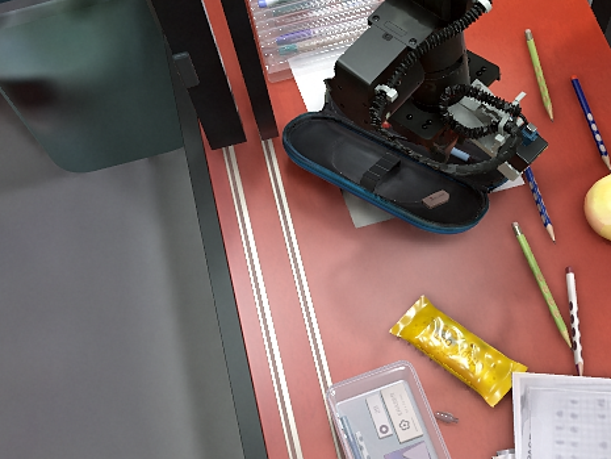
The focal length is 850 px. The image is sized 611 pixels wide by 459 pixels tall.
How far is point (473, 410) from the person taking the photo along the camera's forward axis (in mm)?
818

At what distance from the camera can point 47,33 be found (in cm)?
147.5

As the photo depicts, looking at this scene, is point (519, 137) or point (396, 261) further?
point (396, 261)

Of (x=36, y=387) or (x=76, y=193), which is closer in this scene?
(x=36, y=387)

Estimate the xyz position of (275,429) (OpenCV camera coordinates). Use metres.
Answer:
(-0.029, 0.195, 0.830)

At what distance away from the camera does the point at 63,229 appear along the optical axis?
183.1 cm

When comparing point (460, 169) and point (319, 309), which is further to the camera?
point (319, 309)

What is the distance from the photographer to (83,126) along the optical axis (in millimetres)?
1733

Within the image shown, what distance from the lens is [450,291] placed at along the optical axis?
2.859 feet

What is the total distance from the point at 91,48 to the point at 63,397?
2.222 ft

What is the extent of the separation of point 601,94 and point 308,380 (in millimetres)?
455

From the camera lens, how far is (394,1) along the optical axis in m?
0.689

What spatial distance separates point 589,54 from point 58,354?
46.86 inches

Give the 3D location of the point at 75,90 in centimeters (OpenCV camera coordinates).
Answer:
(-43.9, -26.6, 162.5)

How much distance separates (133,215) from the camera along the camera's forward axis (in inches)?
71.95

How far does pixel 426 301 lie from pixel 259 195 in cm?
22.0

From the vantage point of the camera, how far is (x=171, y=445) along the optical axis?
5.274ft
